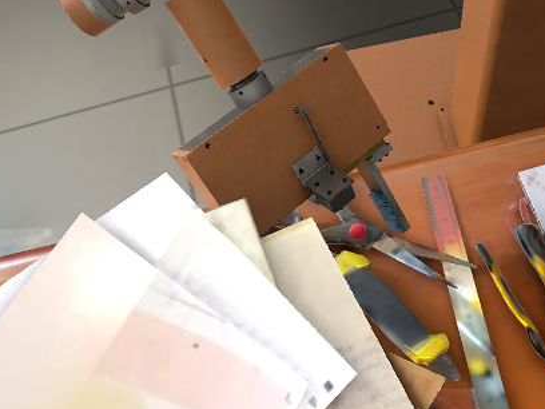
Of pixel (429, 122) and the scissors located at (376, 237), which is a longer way from the camera? Pixel (429, 122)
Estimate how far pixel (534, 123) lies from the long ruler located at (482, 362) in the physical scene. 66.5 centimetres
Depth-wise, pixel (346, 60) or pixel (534, 123): which comes first? Pixel (346, 60)
